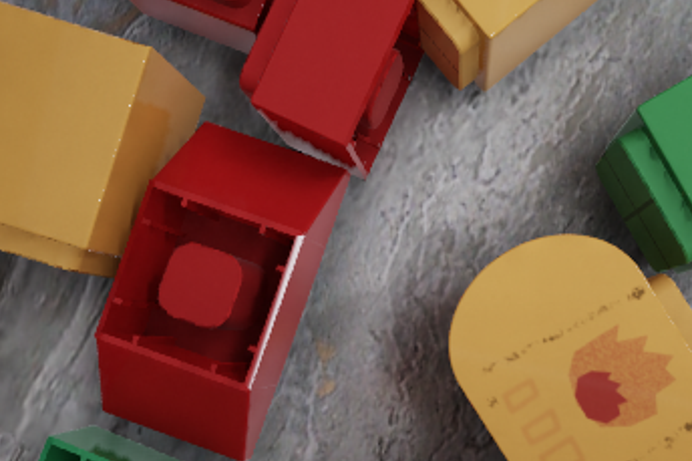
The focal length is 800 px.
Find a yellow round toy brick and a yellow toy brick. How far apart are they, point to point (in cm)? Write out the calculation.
Yellow round toy brick: at (580, 321), depth ≈ 14.3 cm
Yellow toy brick: at (73, 95), depth ≈ 14.3 cm
Difference in the image plane ≈ 9.9 cm
Depth difference = 14.3 - 14.3 = 0.0 cm
Distance = √(difference in the image plane² + depth difference²) = √(9.9² + 0.0²) = 9.9 cm
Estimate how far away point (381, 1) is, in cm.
14.4
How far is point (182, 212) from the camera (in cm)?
16.8
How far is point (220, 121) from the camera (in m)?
0.177
